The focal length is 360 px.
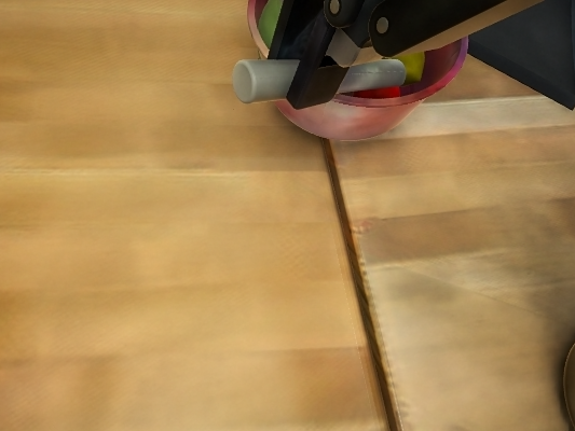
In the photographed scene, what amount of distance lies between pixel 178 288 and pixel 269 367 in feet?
0.19

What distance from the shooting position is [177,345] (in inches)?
6.64

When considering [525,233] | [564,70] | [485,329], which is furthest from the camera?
[564,70]

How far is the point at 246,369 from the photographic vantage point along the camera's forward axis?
168 millimetres

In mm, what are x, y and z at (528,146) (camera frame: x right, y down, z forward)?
(155, -45, 239)

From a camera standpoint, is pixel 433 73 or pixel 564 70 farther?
pixel 564 70

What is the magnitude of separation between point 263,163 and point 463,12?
14.3cm

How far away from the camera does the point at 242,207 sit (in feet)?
0.66

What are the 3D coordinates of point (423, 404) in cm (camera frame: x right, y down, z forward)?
(6.2, 8.7, 17.0)

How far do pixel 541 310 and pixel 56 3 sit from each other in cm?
35.7

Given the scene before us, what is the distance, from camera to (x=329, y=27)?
118 mm

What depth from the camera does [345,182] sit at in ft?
0.70

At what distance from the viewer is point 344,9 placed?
0.11 m

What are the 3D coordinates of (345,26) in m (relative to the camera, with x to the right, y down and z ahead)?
(0.018, -0.058, 0.112)

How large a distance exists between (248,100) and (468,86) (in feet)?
0.62

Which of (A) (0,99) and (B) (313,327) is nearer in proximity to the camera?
(B) (313,327)

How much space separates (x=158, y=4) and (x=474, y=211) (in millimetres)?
254

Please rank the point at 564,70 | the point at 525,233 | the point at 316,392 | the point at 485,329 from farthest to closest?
the point at 564,70 → the point at 525,233 → the point at 485,329 → the point at 316,392

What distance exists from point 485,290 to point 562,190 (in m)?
0.09

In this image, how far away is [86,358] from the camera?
0.16 meters

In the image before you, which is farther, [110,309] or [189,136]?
[189,136]

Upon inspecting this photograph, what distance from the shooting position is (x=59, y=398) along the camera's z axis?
0.508 feet

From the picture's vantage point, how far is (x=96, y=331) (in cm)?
16.7
